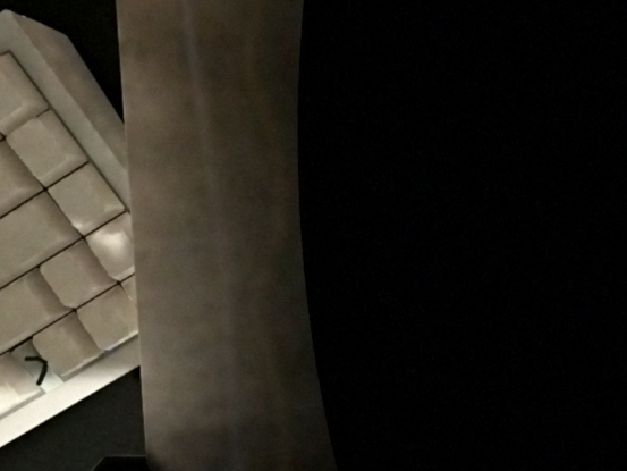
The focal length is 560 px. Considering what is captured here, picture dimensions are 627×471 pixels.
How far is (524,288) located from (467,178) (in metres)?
0.014

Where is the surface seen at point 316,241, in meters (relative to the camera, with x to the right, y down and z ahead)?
(0.000, 0.001, 0.064)

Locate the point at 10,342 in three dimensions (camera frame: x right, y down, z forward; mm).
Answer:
(-103, 37, 200)

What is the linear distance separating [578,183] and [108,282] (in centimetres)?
17.0

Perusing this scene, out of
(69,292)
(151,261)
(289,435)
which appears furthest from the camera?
(69,292)

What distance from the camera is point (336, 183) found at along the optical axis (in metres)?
0.062

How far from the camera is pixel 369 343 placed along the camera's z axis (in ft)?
0.212

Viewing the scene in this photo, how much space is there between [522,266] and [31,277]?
178mm

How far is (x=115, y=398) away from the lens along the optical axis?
23.0 cm

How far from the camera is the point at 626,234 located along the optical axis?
60 millimetres

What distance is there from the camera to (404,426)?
65 mm

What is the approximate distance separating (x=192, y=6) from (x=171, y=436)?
3.2 centimetres

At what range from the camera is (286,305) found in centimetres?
2.0

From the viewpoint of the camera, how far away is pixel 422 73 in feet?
0.197

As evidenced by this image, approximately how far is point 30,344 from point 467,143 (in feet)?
0.628

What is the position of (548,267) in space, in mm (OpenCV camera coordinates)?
(26, 4, 61)

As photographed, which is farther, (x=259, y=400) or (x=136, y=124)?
(x=136, y=124)

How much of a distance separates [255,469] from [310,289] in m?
0.040

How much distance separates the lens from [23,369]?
0.684ft

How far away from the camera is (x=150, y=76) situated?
4.3 cm

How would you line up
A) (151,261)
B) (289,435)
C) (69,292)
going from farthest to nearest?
(69,292), (151,261), (289,435)

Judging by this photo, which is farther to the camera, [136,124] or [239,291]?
[136,124]

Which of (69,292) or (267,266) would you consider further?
(69,292)
